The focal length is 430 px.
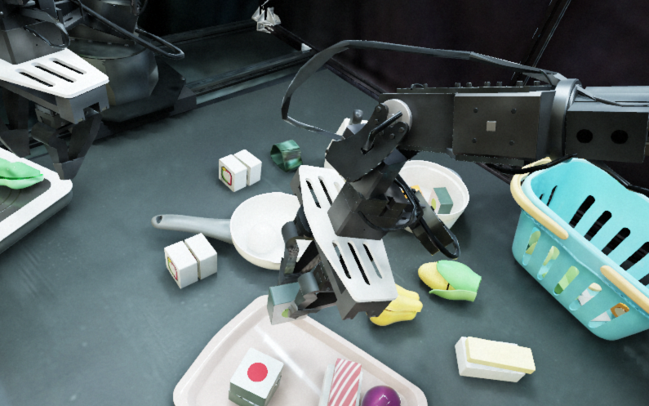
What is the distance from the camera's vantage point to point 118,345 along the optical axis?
0.453m

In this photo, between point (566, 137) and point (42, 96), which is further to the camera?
point (42, 96)

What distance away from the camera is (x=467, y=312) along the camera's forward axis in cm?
54.7

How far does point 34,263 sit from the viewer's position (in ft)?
1.651

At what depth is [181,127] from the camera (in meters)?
0.716

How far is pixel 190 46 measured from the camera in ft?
2.990

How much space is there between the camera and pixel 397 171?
12.96 inches

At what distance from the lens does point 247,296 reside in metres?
0.515

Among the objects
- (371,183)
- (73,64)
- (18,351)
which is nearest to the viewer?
(371,183)

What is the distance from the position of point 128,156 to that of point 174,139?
73mm

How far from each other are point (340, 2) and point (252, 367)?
0.730 m

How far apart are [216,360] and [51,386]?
0.472ft

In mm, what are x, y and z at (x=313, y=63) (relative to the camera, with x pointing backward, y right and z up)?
(-275, -7, 88)

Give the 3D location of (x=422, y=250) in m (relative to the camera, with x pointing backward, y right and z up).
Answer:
(-0.610, 0.140, -0.067)

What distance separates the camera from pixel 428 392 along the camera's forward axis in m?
0.465

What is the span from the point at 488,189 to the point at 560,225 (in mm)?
237

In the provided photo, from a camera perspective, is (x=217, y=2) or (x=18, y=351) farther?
(x=217, y=2)

